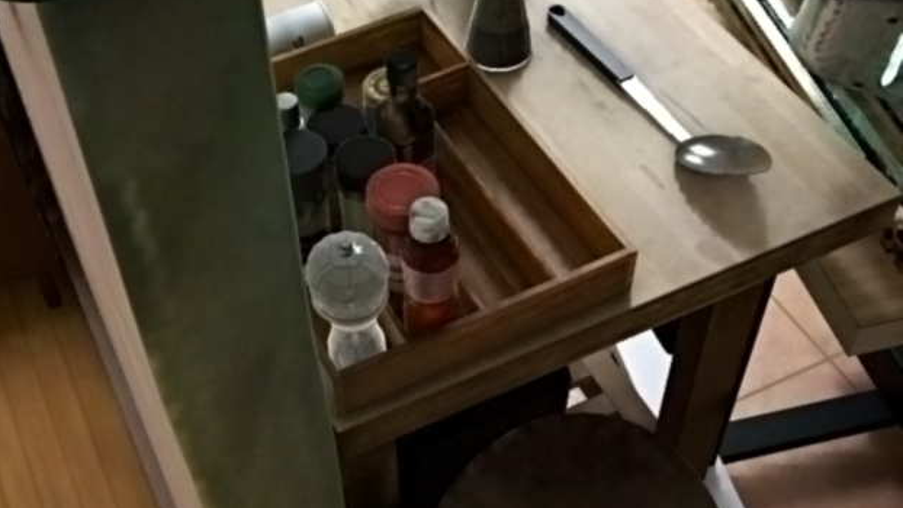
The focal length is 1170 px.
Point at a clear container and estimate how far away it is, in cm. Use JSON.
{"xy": [343, 279], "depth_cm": 80.6}
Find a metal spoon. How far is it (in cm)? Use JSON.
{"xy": [729, 161], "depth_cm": 101.7}
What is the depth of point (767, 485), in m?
1.844
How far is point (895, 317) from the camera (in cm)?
103.8
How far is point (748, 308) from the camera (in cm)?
118.8
